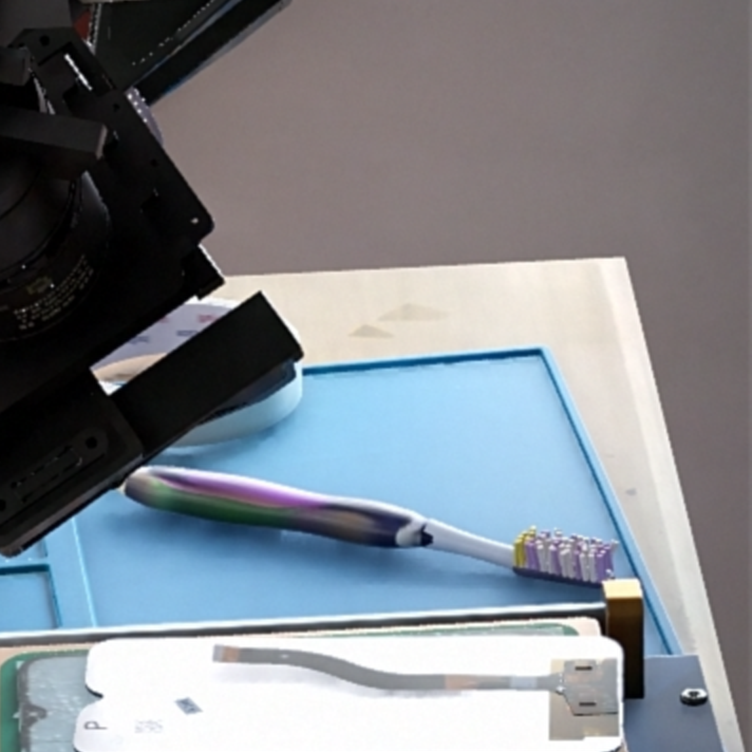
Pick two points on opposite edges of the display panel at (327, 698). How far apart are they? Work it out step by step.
Physical size ≈ 14.9 cm
Edges: (100, 698), (620, 698)
Size in the image = 620 - 100 = 520 px
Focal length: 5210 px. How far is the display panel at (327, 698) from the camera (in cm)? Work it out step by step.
Depth = focal length × physical size / size in the image = 5210 × 14.9 / 520 = 149.3 cm
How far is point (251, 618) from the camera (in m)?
1.815
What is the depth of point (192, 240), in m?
1.413
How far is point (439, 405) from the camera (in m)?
1.969
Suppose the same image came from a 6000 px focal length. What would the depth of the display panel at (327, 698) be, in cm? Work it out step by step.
Depth = focal length × physical size / size in the image = 6000 × 14.9 / 520 = 171.9 cm
